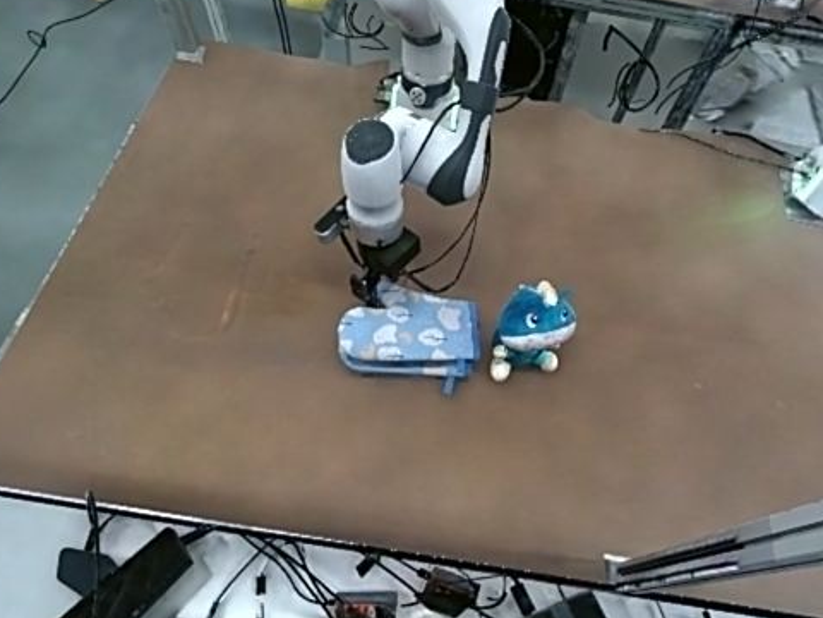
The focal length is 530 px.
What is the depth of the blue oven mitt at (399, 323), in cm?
102.1
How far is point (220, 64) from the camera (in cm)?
134.7
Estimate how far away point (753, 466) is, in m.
1.02
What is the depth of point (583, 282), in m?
1.16
